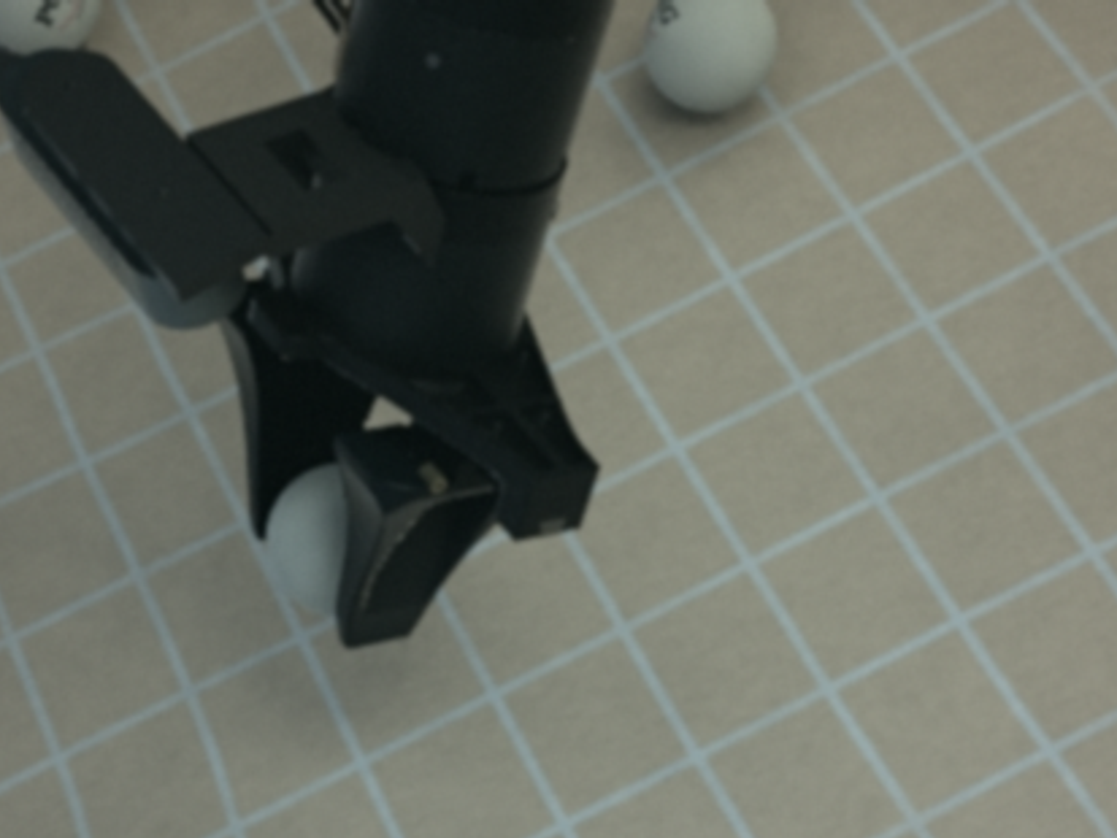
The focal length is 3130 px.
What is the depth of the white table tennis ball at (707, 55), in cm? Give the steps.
Physical size ~ 3.9 cm
Edges: (644, 55), (775, 55)
Size in pixels = 775 - 644 = 131 px
Depth = focal length * physical size / size in pixels = 3130 * 3.9 / 131 = 93.2 cm
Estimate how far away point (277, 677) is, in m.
0.890
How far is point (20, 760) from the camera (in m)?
0.899
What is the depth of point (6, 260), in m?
1.005
